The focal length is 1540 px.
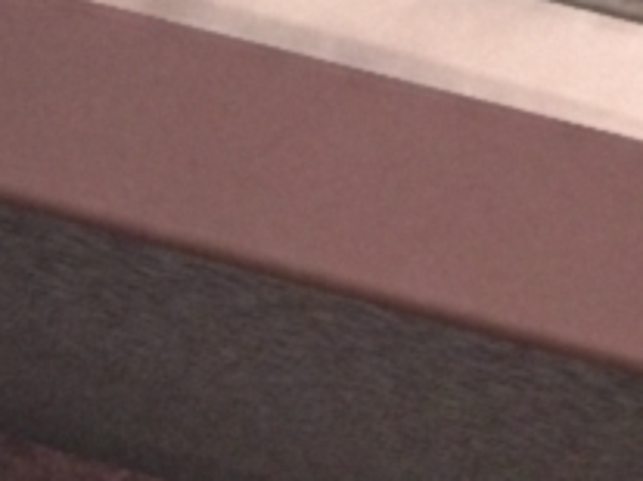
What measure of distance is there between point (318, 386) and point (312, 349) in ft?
0.200

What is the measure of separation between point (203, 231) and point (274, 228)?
14 mm

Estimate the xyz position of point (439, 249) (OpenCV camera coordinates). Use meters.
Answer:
(0.022, 0.002, 0.289)

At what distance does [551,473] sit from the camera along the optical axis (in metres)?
0.473

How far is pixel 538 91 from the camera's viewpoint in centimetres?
54.3

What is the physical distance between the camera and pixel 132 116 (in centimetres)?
29.9

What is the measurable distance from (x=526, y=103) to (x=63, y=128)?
0.273 meters

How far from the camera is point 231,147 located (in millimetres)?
296

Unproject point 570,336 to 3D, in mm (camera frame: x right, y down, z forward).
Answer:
(46, 18, 283)

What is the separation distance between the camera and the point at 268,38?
0.554 meters

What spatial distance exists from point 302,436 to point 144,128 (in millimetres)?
292

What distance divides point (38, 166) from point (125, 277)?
0.204 ft

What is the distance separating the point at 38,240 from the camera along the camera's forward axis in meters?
0.341

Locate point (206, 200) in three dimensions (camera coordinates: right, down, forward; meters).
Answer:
(-0.022, -0.008, 0.294)

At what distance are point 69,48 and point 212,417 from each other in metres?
0.317

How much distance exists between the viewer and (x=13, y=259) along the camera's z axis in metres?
0.375

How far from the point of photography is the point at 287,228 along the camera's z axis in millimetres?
292

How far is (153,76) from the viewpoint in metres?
0.301
